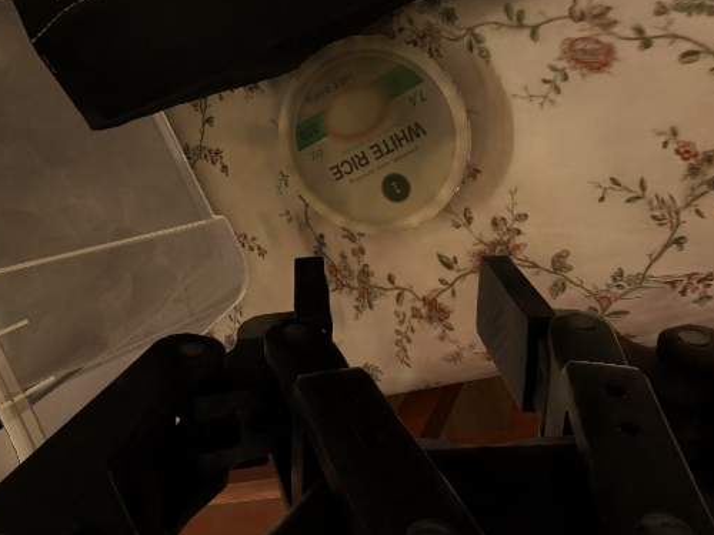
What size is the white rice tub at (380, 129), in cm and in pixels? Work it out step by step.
Actual size ≈ 12.5 cm
Edge pixels: (374, 34), (374, 233)
Size in the image = 233 - 34 = 199 px
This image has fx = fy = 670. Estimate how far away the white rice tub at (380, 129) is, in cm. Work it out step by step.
Depth = focal length · actual size / size in the image = 670 · 12.5 / 199 = 42.1 cm
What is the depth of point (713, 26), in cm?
35.0
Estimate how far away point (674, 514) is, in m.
0.074
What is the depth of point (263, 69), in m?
0.425
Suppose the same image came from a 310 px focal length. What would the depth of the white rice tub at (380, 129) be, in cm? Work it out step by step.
Depth = focal length · actual size / size in the image = 310 · 12.5 / 199 = 19.5 cm
